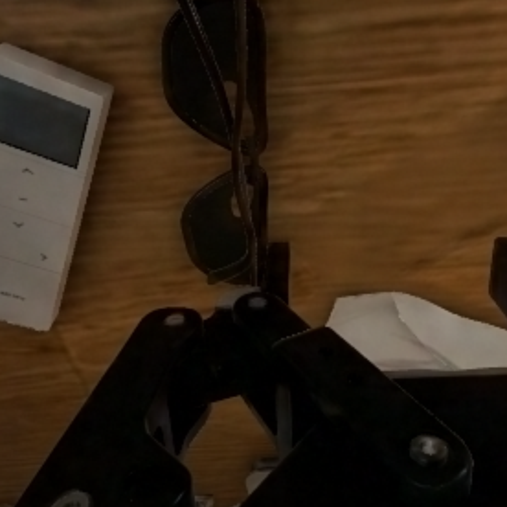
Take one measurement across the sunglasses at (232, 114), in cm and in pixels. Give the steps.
True size ≈ 3.5 cm
Edge pixels: (178, 116), (266, 114)
Size in pixels = √((266 - 178)² + (116 - 114)²) = 88 px
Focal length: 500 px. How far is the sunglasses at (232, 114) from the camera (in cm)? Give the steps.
Distance = focal length · true size / size in pixels = 500 · 3.5 / 88 = 19.9 cm
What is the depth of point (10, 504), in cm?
35.8
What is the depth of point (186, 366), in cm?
11.0
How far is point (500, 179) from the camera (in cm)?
22.2
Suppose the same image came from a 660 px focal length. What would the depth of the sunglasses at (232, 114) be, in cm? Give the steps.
Distance = focal length · true size / size in pixels = 660 · 3.5 / 88 = 26.2 cm
